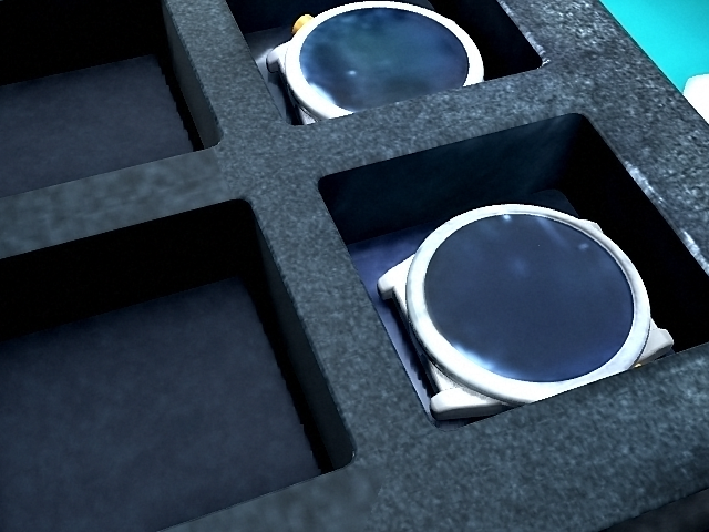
Input: Say whether the watch case located at (x=566, y=284) is located less than 0.1 m from the camera that shot this. Answer in JSON.
Output: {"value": false}
Input: How far would I have to move to get from the watch case located at (x=566, y=284) to the spot at (x=144, y=18) in a straight line (m)? Answer in JSON.
Output: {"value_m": 0.133}
Input: Looking at this photo, would you say the spot at (x=144, y=18) is nearer to the camera than the spot at (x=13, y=529)? Answer in JSON.
Output: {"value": false}
Input: what is distance between the spot at (x=13, y=529) and the spot at (x=47, y=442)
Answer in m. Answer in JSON.
Output: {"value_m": 0.018}
Input: Compute the depth of the spot at (x=47, y=442) in camera coordinates. Answer in m. Answer in JSON.
Output: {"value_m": 0.185}
